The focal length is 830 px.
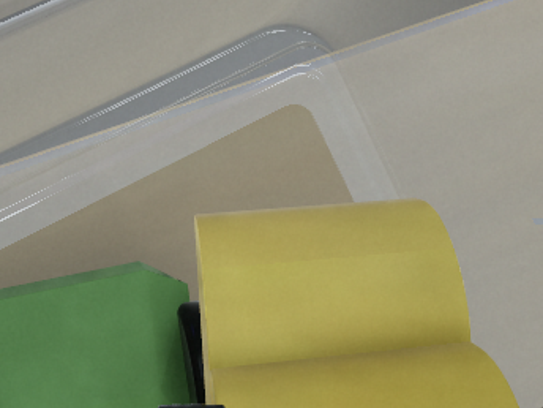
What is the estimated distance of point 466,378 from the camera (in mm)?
91

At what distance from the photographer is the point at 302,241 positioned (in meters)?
0.104

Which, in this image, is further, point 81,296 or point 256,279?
point 81,296

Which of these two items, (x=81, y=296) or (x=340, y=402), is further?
(x=81, y=296)

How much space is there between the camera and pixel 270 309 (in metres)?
0.099

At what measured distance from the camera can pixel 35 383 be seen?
176 millimetres

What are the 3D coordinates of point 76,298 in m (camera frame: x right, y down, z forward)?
(-0.042, 0.020, 0.183)

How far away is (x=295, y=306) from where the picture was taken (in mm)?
99

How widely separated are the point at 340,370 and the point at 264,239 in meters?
0.020

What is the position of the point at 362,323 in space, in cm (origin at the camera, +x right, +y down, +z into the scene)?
(1.1, 1.4, 10.0)

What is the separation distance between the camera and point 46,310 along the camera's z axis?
7.13 inches

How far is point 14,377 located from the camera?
0.176m

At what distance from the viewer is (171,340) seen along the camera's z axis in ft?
0.604

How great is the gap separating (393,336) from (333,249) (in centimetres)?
1.3

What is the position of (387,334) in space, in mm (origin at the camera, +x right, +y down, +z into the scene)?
(14, 15, 100)

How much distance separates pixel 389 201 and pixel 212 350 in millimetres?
34

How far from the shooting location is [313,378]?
0.302 feet

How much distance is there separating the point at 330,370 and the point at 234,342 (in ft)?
0.039

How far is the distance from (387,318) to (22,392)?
0.336ft

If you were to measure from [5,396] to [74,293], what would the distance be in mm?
25
